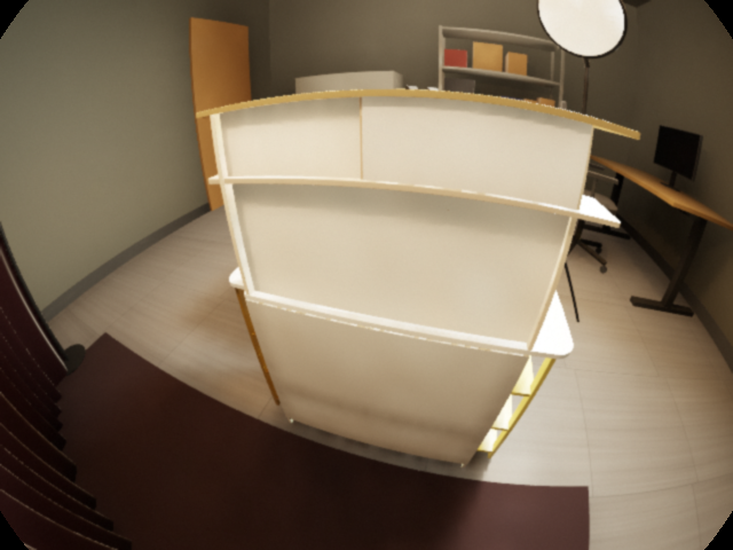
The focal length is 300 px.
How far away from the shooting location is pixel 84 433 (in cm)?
72.0

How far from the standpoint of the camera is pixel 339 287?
56.8cm

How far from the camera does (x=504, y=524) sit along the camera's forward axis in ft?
1.935

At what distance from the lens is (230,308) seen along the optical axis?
1477 mm

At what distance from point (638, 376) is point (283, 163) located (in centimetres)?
165.6

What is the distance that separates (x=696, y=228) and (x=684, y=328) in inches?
25.73

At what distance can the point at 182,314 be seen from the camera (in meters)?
1.425

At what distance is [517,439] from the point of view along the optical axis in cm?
83.8

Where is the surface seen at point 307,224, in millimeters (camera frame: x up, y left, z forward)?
(90, 104, 517)

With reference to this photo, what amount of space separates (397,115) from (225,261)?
1853 millimetres

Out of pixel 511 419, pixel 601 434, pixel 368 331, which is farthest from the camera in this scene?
pixel 601 434

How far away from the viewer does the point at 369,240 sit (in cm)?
49.5

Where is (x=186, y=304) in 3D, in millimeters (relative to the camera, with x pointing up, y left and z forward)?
(-167, 1033, 1503)

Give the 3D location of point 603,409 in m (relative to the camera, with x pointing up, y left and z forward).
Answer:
(-0.545, -0.957, 0.864)

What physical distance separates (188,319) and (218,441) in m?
0.785

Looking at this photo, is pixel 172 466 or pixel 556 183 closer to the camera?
pixel 556 183

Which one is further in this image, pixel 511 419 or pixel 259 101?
pixel 511 419

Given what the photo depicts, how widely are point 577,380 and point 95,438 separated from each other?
2021 mm

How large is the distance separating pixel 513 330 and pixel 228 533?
0.925m

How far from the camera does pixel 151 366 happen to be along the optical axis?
1.093m

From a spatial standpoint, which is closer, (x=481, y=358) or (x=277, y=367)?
(x=481, y=358)

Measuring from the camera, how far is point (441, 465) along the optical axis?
793mm

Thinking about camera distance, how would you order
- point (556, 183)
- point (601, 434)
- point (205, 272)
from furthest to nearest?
point (205, 272), point (601, 434), point (556, 183)
